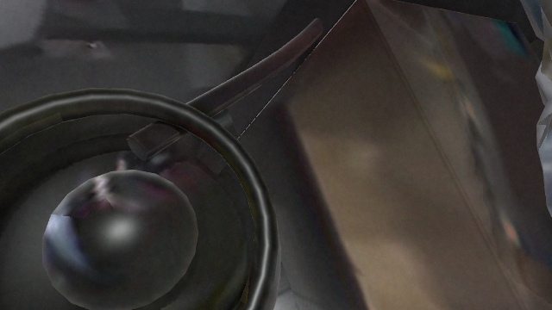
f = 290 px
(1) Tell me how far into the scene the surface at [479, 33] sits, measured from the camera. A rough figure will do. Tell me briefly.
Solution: 0.36 m.
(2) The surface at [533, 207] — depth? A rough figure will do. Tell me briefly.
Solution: Its depth is about 0.27 m.
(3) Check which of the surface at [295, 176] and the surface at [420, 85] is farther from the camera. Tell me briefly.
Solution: Probably the surface at [295, 176].
